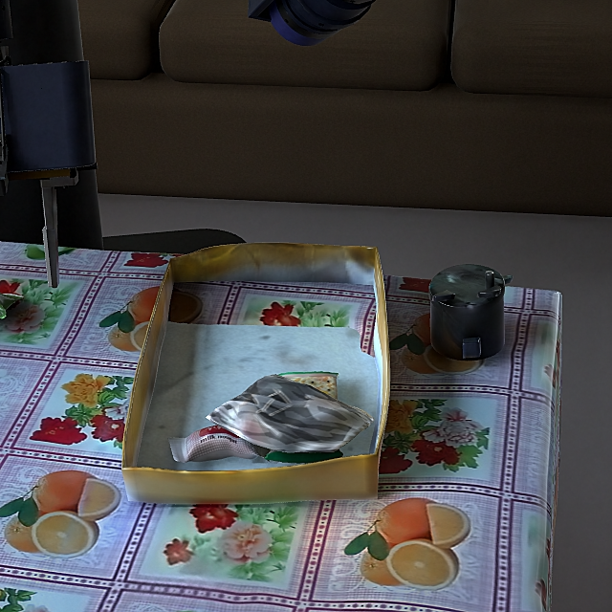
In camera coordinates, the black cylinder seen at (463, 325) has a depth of 108.9 centimetres.
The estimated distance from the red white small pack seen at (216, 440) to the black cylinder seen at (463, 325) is 22.8 centimetres.
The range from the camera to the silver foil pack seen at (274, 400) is 100.3 centimetres.
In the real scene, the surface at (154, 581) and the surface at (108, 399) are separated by 21.5 centimetres, point to point.
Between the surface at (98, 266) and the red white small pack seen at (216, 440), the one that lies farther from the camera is the surface at (98, 266).
